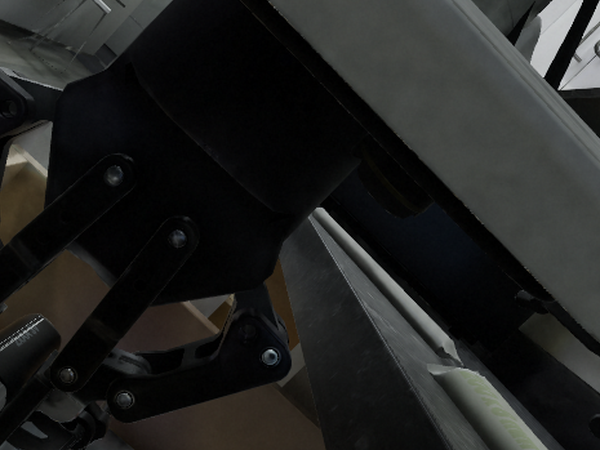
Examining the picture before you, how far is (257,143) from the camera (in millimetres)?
164

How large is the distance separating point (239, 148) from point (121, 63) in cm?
4.7

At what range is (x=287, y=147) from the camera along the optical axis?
0.548 feet

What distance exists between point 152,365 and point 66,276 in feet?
0.458

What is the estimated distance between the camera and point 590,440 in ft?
3.281

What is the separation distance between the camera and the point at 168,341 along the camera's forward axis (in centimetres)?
34.7

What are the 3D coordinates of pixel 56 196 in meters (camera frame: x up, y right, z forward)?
(0.009, -0.073, 0.187)

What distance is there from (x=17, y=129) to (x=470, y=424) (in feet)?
0.632

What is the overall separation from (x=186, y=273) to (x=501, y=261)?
0.103 metres

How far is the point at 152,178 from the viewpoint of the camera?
7.40 inches

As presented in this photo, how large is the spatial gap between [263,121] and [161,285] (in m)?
0.060

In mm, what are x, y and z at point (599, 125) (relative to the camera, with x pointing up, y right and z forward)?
(181, 537, 1223)

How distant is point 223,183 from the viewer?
0.190 meters

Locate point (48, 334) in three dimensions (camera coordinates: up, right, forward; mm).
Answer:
(-44, -101, 251)

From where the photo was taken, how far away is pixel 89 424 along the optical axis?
24.9 cm

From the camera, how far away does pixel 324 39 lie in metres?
0.103

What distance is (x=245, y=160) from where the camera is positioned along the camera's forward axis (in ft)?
0.540
